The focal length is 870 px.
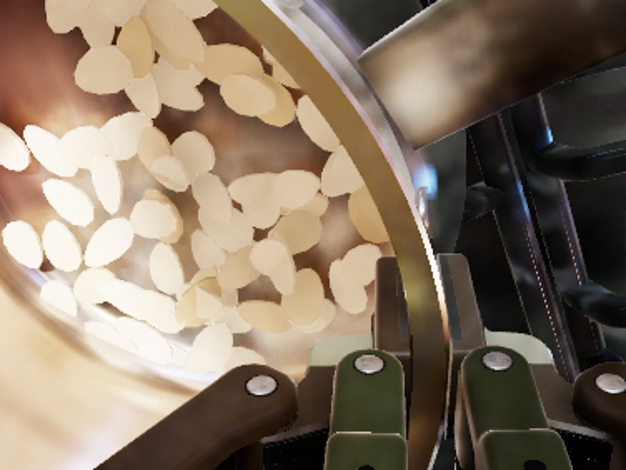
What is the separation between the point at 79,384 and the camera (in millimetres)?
289

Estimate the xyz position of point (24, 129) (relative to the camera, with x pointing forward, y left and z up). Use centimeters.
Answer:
(28.5, 9.2, 3.4)

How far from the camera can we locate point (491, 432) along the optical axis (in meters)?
0.13

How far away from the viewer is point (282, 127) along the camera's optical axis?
257 mm

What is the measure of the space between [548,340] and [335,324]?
0.353ft

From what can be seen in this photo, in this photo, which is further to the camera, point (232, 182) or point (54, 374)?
point (54, 374)

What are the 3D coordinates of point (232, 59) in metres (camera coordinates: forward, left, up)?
(0.246, 0.022, 0.049)

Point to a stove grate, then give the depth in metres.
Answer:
(526, 120), 0.309 metres

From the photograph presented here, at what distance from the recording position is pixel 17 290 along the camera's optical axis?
29.9 centimetres

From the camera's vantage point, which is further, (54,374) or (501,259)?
(501,259)

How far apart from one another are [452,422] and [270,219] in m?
0.12

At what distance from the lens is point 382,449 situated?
0.405 feet

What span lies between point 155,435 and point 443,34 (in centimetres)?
8.4

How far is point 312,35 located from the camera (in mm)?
160

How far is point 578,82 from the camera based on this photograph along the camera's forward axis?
0.33m

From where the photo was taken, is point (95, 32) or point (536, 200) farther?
point (536, 200)

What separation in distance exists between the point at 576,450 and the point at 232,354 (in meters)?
0.17

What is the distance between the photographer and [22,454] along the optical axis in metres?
0.26
